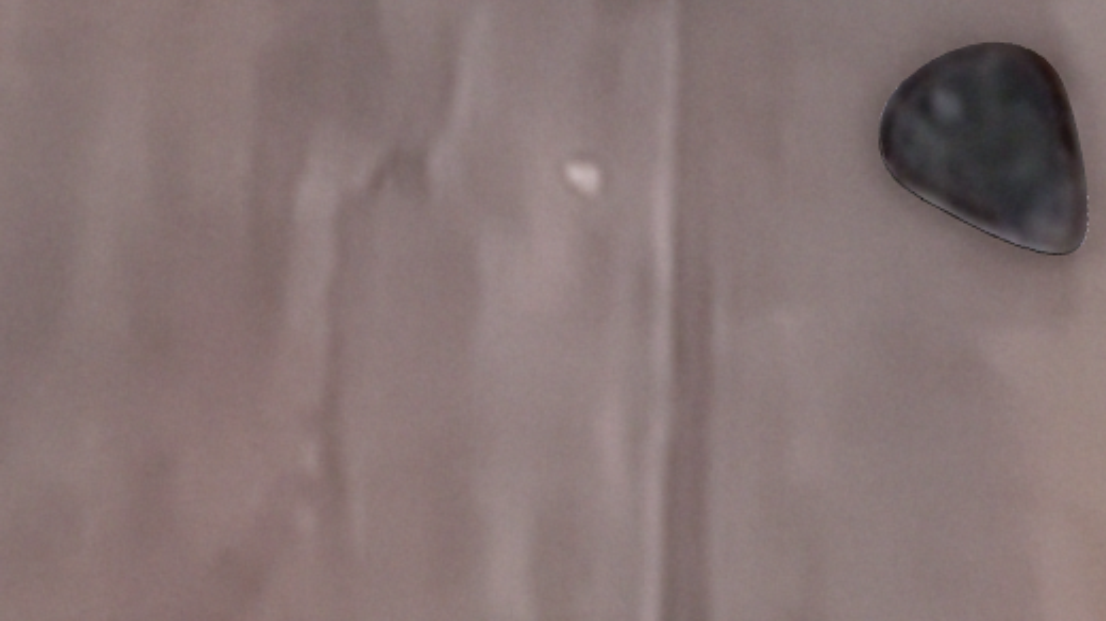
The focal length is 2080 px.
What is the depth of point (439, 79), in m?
0.265
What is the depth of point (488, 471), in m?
0.247
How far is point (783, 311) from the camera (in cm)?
25.7
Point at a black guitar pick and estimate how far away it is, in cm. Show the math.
Pixel: (1004, 162)
Edges: (900, 87), (1086, 180)
Apparent size = sqrt((1086 - 900)**2 + (180 - 87)**2) = 208 px
Real size ~ 2.6 cm
Distance = focal length * real size / apparent size = 2080 * 2.6 / 208 = 26.0 cm
